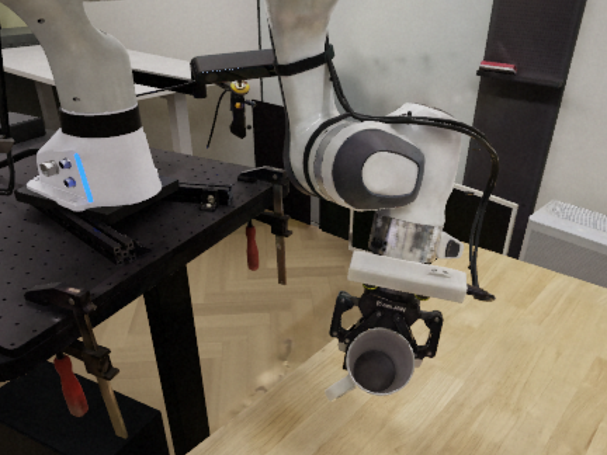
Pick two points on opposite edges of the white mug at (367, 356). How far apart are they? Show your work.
Physical size ≈ 8.1 cm
Edges: (365, 331), (371, 395)
Apparent size = √((371 − 365)² + (395 − 331)²) = 64 px
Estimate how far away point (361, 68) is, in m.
2.364
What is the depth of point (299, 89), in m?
0.634
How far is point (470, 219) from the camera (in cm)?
207.4
